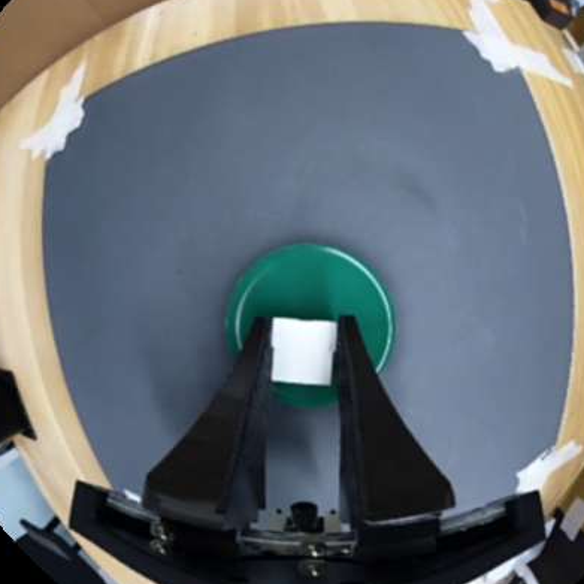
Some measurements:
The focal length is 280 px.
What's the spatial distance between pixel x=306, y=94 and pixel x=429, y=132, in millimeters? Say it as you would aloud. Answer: Seventy-six millimetres
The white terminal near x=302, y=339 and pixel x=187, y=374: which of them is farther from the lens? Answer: Pixel x=187, y=374
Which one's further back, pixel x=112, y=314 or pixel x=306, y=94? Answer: Pixel x=112, y=314
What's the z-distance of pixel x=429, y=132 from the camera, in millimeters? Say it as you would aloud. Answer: One hundred thirty millimetres
